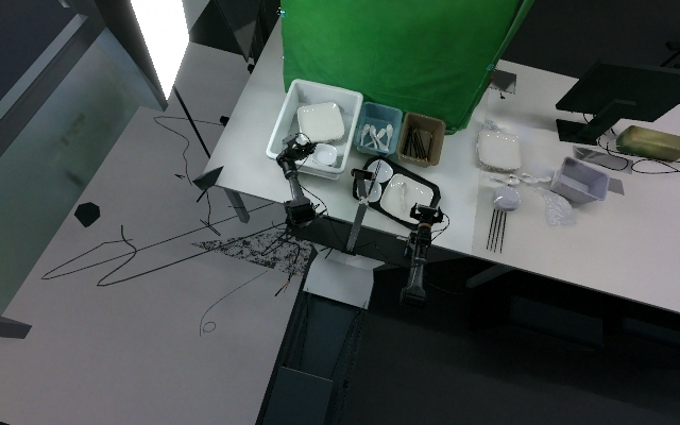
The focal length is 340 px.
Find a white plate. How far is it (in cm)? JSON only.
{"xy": [392, 201], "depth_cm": 177.3}
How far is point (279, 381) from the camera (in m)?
1.393
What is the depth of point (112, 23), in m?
1.143
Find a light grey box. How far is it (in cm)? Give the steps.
Location: (588, 184)
Edge pixels: (573, 200), (589, 165)
Size in pixels = √((589 − 573)² + (200 − 165)²) = 38 px
True size ≈ 19.7 cm
Depth = focal length × true size ÷ size in pixels = 340 × 19.7 ÷ 38 = 176.3 cm
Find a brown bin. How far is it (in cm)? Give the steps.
Location: (435, 153)
Edge pixels: (400, 135), (441, 145)
Size in pixels = √((441 − 400)² + (145 − 135)²) = 42 px
True size ≈ 22.8 cm
Depth = focal length × true size ÷ size in pixels = 340 × 22.8 ÷ 42 = 184.6 cm
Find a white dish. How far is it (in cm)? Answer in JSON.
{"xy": [506, 197], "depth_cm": 176.7}
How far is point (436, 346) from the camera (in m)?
2.232
